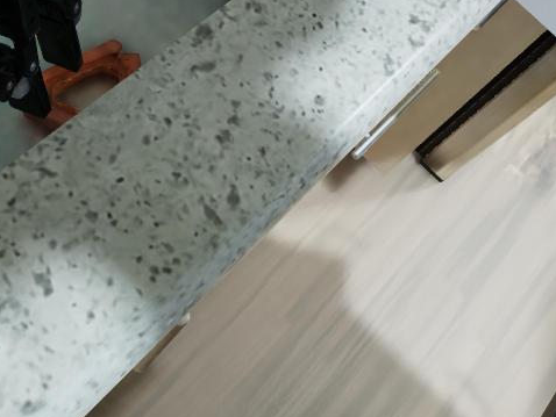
Tell me which of the surface at column 484, row 336 and the surface at column 282, row 47 sits nearer to the lens.
the surface at column 282, row 47

How far from the camera would you say the surface at column 195, row 208 is? In cm, please.
31.2 cm

i need the depth for the surface at column 308, row 195
In cm, please.
132.0 cm

Which of the surface at column 504, row 41 and the surface at column 350, row 416 is the camera farther from?
the surface at column 350, row 416

How far is the surface at column 195, row 208 to the surface at column 484, row 336? In cm, please.
111.7 cm

Judge whether the surface at column 373, row 250 lies more than 60 cm away from the camera. Yes or no?
yes

